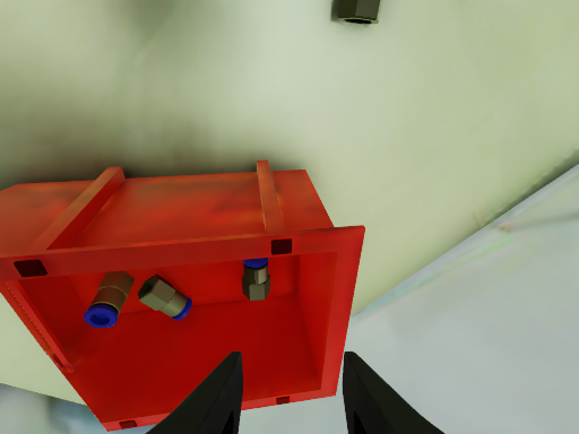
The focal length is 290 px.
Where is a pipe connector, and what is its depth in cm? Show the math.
Location: (156, 300)
Opposite edges: (143, 284), (187, 313)
Size in the image = √((187 − 143)² + (313 − 284)²) = 53 px
Actual size ≈ 3.2 cm
Depth = focal length × actual size ÷ size in the image = 290 × 3.2 ÷ 53 = 17.5 cm
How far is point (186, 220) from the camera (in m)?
0.11
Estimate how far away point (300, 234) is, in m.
0.09
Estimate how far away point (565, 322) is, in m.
0.14
